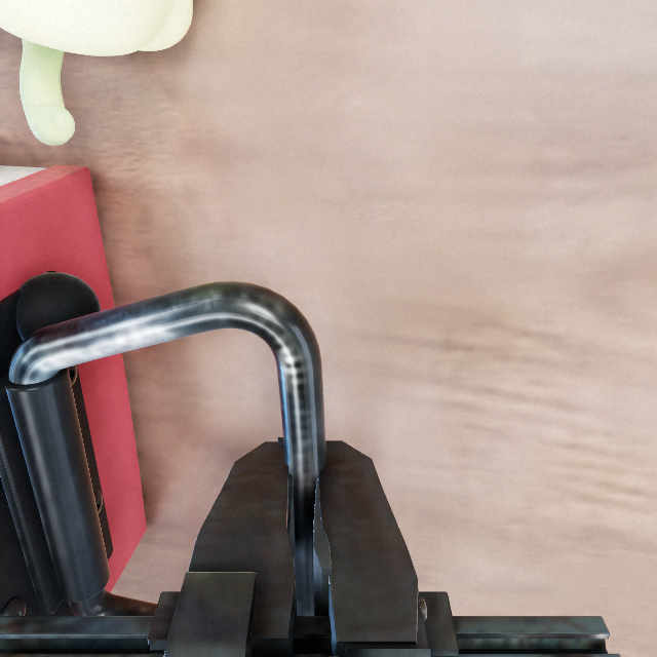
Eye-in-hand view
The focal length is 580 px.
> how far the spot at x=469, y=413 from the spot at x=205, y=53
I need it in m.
About 0.103m
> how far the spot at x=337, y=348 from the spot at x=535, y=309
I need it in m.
About 0.048m
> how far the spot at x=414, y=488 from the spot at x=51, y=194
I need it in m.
About 0.117m
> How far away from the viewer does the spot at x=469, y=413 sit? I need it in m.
About 0.147m
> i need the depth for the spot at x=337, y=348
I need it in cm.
About 14.5cm
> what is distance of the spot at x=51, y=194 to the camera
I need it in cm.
About 12.2cm
